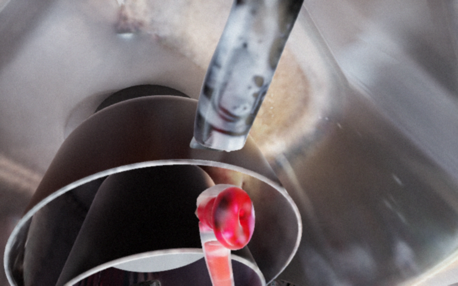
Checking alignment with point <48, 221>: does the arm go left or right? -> left
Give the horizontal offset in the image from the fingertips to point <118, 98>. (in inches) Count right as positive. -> -3.5
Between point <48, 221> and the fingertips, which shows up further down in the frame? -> The fingertips
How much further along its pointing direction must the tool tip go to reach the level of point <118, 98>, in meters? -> 0.155
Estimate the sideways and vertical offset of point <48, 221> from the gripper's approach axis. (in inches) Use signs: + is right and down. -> (-5.1, 1.7)
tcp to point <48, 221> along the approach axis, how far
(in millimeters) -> 93
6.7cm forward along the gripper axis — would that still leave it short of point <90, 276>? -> Yes
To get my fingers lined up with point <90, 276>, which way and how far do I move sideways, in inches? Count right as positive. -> -4.1
